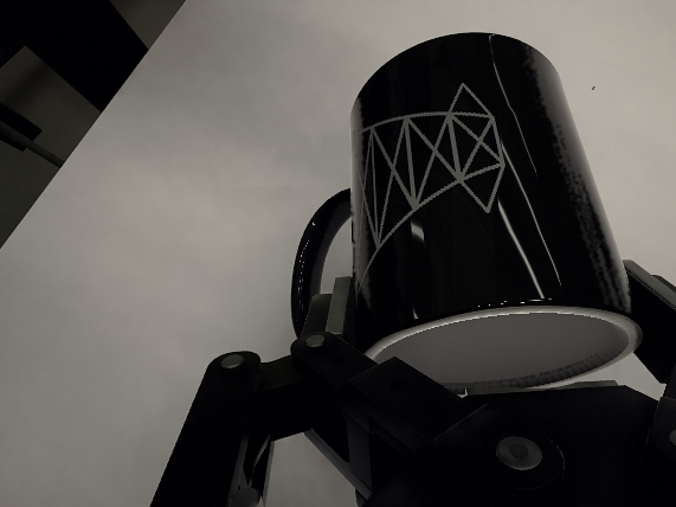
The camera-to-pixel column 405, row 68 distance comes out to 0.15 m.
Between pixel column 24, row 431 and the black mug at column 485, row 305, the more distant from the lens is pixel column 24, row 431.
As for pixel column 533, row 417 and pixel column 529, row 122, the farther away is pixel column 529, row 122.
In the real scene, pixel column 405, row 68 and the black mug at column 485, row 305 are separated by 0.09 m, point to point.
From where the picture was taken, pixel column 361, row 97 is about 0.17 m away.
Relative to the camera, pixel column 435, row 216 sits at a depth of 0.12 m.
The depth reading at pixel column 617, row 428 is 0.08 m.
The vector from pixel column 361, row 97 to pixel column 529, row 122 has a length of 0.06 m.
